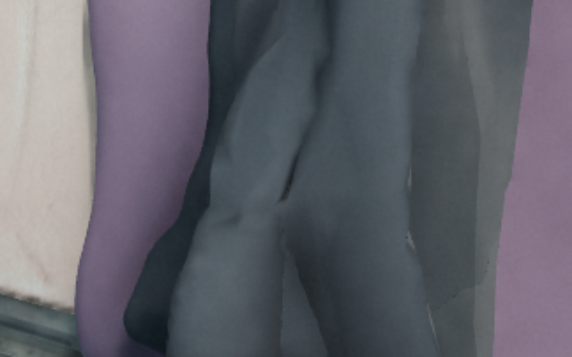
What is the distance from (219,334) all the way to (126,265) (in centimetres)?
26.9

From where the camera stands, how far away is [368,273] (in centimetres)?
12.1

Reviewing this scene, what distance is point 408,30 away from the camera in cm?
11.8

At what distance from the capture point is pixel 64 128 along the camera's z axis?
0.433 metres

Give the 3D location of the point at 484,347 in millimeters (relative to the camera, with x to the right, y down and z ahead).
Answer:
(30, 25, 197)

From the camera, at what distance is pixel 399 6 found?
0.117m

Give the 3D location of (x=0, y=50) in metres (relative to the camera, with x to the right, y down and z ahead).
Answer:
(-0.098, -0.044, 0.439)

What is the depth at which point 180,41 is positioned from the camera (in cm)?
36.1

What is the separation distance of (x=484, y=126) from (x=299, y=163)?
0.078m

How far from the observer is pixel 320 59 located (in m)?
0.124

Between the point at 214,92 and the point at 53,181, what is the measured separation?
4.15 inches

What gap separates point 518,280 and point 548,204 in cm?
2.2

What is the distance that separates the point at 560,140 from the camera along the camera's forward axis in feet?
1.056

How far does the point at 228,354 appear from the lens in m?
0.117

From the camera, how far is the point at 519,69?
0.779 feet

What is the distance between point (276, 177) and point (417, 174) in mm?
40

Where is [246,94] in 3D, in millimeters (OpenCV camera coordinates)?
(-4, -8, 129)
